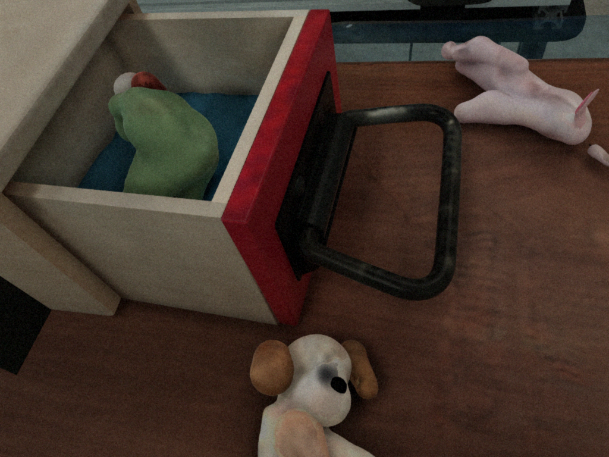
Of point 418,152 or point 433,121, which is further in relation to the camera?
point 418,152

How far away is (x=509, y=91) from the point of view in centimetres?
24.3

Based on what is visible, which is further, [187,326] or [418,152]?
[418,152]

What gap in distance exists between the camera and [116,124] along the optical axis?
0.181 meters

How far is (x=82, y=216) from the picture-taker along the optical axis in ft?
0.521

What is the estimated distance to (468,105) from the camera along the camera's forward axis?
246 millimetres

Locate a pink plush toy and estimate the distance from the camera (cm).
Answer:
(571,117), 21.7 cm

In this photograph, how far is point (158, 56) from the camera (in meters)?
0.230

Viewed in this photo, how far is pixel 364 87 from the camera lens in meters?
0.287

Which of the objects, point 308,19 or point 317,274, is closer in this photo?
point 308,19

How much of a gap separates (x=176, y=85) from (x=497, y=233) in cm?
18.2

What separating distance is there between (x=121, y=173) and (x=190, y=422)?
4.63 inches

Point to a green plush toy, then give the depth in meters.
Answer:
[168,133], 0.163 meters

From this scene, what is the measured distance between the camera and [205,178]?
0.632 feet

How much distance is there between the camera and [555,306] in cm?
18.9

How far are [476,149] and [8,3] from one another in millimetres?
240

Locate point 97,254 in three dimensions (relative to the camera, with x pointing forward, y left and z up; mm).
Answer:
(186, 86, -11)

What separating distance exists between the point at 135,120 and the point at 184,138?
0.018 metres

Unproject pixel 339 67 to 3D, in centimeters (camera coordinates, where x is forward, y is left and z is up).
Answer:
(30.2, -2.3, 10.8)
